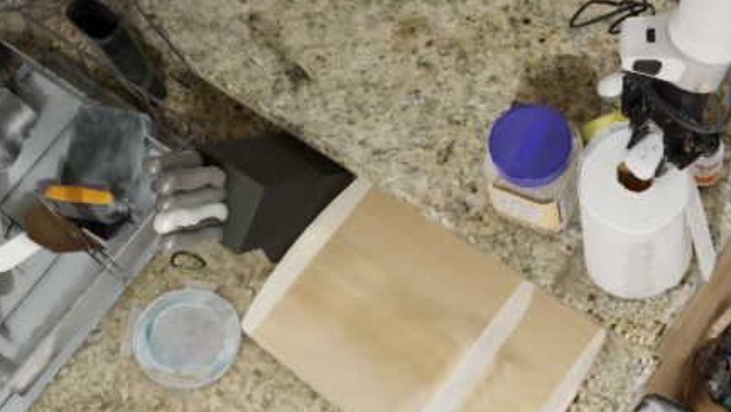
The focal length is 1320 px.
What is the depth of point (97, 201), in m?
1.929
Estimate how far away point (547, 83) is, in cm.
200.2
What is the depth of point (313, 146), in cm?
201.0
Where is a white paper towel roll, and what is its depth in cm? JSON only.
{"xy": [650, 257], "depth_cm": 172.6}
